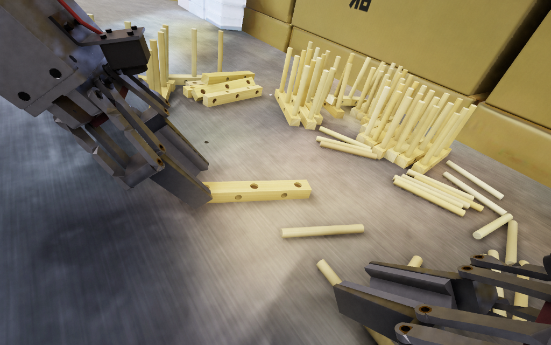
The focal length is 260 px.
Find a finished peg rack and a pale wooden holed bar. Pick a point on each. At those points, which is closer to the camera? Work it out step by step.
Finished peg rack: at (287, 107), depth ≈ 48.3 cm
Pale wooden holed bar: at (247, 191), depth ≈ 27.9 cm
Comparison: 27.9 < 48.3
Closer to the camera: pale wooden holed bar
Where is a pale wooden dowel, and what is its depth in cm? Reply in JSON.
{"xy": [297, 232], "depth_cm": 25.6}
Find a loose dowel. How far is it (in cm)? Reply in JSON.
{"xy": [478, 209], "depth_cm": 35.5}
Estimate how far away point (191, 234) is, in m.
0.24
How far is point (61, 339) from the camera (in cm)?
16.1
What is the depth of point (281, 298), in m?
0.21
